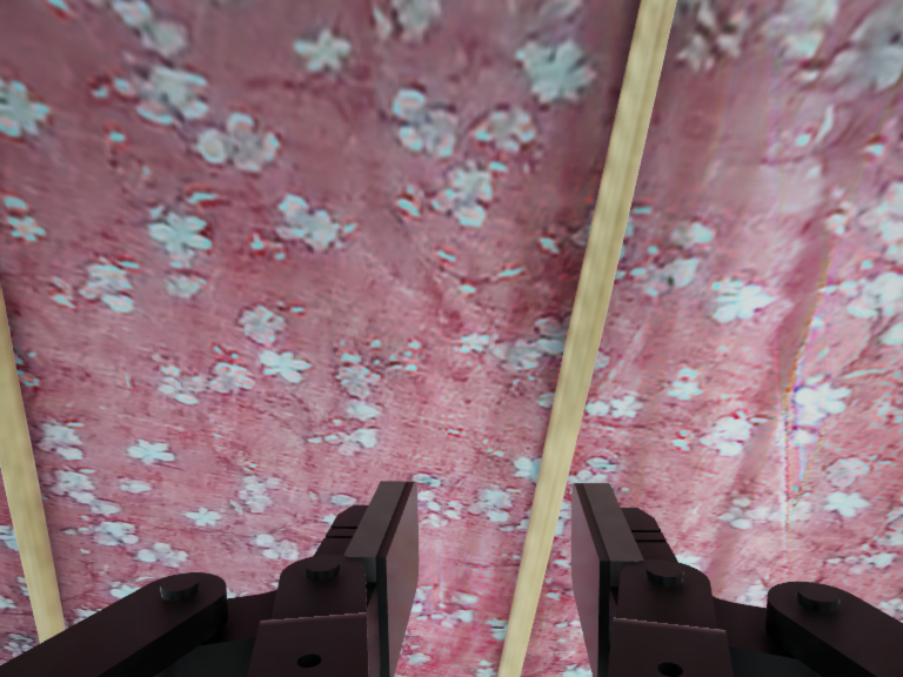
<question>Ignoring left-right and up-down, how far ahead of the fingers along the approach axis is the surface at (35, 564)?
A) 5.6 cm
B) 2.7 cm</question>
<answer>A)</answer>
<question>In this wrist-cam shot, is the wooden chopstick seen at (611, 212) on the left or the right side of the fingers?
A) right
B) left</question>
<answer>A)</answer>
<question>Left or right of the claw is the surface at (35, 564)?
A) left
B) right</question>
<answer>A)</answer>
<question>Along the approach axis only, how far from the fingertips to the wooden chopstick seen at (611, 212)?</question>
<answer>0.8 cm</answer>
